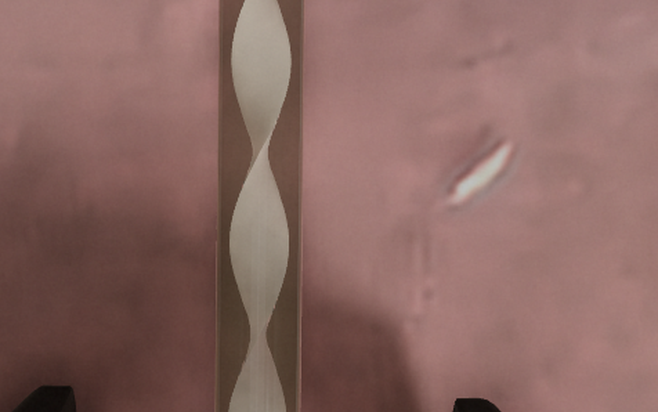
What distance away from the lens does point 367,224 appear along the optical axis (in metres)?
0.125

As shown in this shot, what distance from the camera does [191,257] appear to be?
0.411 ft

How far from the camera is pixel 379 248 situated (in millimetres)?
126

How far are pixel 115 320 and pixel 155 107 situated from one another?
0.80 inches

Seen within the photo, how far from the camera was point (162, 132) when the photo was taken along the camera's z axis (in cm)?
12.5

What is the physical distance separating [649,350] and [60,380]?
55 millimetres

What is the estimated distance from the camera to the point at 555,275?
0.126 meters

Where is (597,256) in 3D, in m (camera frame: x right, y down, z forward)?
(0.025, 0.005, 0.126)

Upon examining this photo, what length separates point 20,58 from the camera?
0.125 meters

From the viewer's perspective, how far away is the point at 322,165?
0.411 ft

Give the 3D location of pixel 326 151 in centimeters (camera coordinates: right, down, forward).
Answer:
(0.0, -0.5, 12.5)

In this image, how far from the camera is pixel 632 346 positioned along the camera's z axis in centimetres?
12.6

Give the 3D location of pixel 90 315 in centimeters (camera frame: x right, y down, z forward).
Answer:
(-2.3, 1.0, 12.5)

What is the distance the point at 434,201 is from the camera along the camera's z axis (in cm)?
12.5
